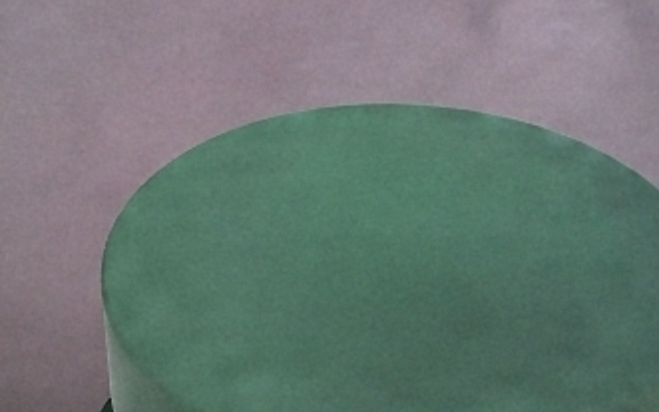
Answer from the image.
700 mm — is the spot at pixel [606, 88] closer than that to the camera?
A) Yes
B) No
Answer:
A) Yes
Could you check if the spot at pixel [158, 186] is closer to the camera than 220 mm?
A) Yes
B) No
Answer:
A) Yes
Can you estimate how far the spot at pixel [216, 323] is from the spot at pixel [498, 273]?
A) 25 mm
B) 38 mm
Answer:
A) 25 mm
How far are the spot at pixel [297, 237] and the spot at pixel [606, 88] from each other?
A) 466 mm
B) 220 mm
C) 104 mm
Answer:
B) 220 mm
